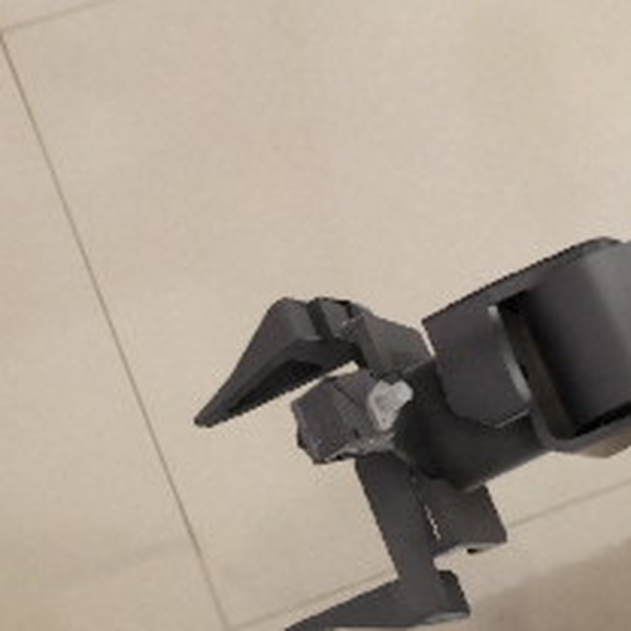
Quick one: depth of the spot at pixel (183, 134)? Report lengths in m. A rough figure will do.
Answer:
The camera is 1.3 m from the spot at pixel (183, 134).
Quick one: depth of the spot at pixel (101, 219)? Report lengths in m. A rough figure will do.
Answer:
The camera is 1.2 m from the spot at pixel (101, 219).
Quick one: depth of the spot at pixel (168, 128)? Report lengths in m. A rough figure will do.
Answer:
The camera is 1.3 m from the spot at pixel (168, 128).
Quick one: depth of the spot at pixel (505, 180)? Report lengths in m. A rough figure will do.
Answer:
The camera is 1.2 m from the spot at pixel (505, 180).
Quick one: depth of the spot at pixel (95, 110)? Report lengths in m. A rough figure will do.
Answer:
The camera is 1.3 m from the spot at pixel (95, 110).
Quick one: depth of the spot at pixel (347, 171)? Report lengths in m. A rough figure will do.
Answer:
The camera is 1.2 m from the spot at pixel (347, 171).
